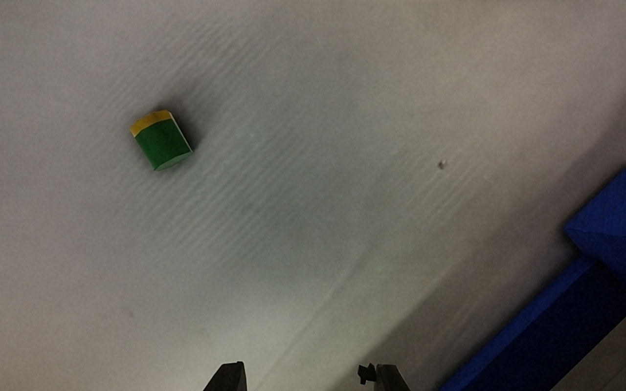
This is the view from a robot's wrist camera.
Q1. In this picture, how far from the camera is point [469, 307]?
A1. 0.187 m.

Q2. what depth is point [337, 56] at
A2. 0.180 m.

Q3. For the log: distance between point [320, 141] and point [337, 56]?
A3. 0.037 m.

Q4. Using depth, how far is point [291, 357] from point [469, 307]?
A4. 0.083 m.

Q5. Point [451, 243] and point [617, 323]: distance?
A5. 0.079 m.

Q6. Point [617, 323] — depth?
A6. 0.181 m.

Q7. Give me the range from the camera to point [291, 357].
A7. 0.181 m.

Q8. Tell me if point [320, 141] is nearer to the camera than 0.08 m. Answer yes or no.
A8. No.

